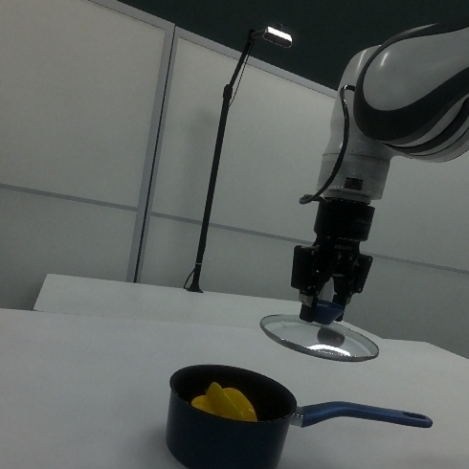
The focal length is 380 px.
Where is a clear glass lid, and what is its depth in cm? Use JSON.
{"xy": [321, 331], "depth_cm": 52.7}
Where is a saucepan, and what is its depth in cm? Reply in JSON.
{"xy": [234, 451], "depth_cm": 44.8}
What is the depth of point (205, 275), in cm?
182.0
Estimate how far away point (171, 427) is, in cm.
48.9
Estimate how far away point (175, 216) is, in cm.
170.0
